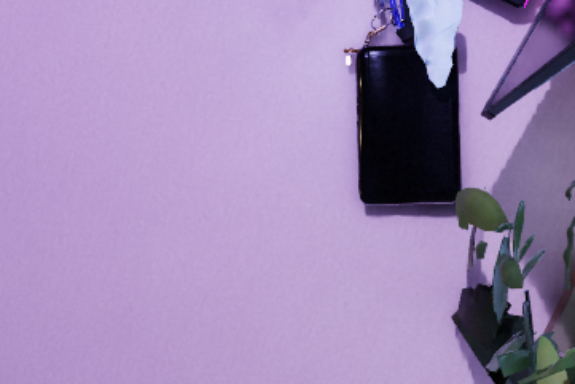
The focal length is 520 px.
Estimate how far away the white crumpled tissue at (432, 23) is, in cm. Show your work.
Real size ≈ 5.0 cm
Endpoints: (412, 23), (460, 23)
Size in pixels = 460 - 412 = 48 px
Depth = focal length × real size / size in pixels = 520 × 5.0 / 48 = 54.2 cm
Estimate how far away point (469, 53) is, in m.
0.55
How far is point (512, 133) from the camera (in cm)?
54.7
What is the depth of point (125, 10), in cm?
59.2
